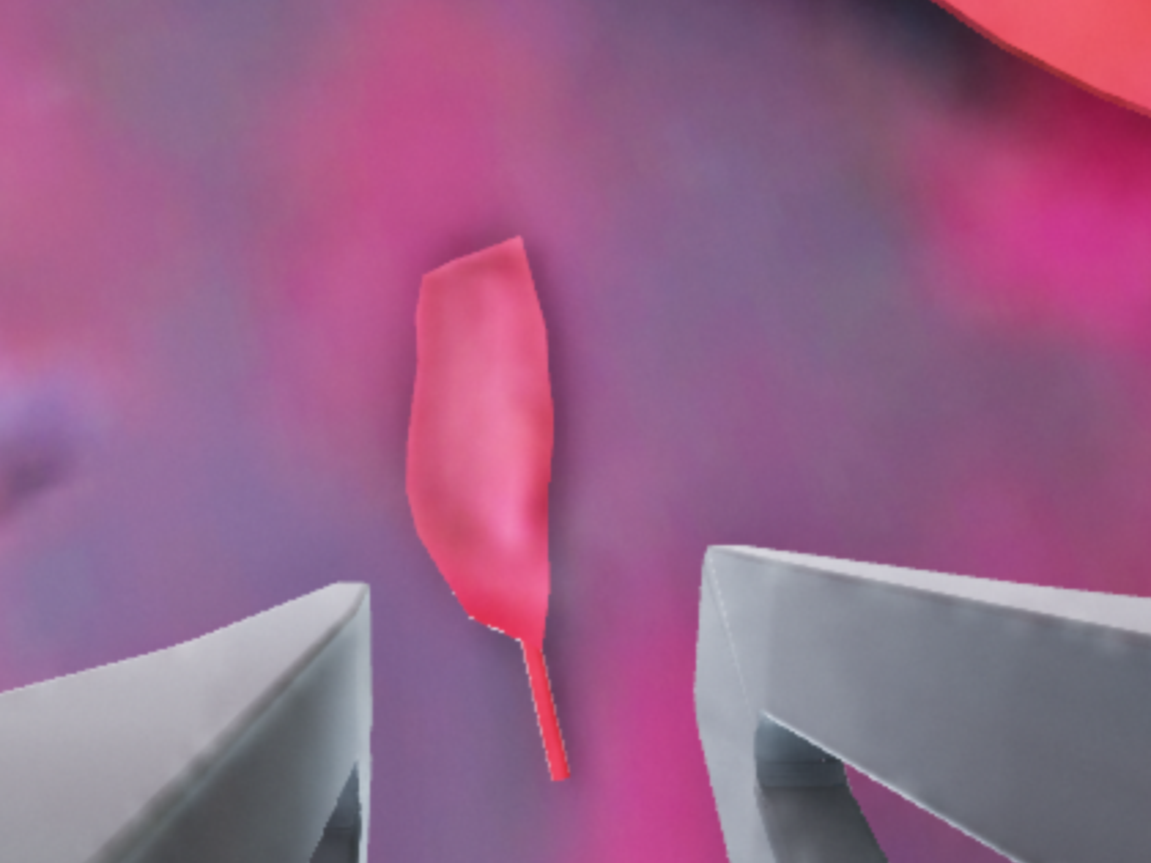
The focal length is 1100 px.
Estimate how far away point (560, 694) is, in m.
0.118
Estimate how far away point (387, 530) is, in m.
0.125
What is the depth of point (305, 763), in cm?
4.8
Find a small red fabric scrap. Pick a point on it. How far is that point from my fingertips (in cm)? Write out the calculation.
Where the fingertips would meet: at (533, 643), depth ~ 8.6 cm
Small red fabric scrap: at (478, 478), depth ~ 12.3 cm
Ahead = object depth - fingertip depth = 12.3 - 8.6 = 3.7 cm
Right of the fingertips ~ -0.2 cm
Down from the fingertips ~ -0.8 cm
Total distance = sqrt(ahead**2 + right**2 + down**2) = sqrt(3.7**2 + (-0.2)**2 + (-0.8)**2) = 3.8 cm
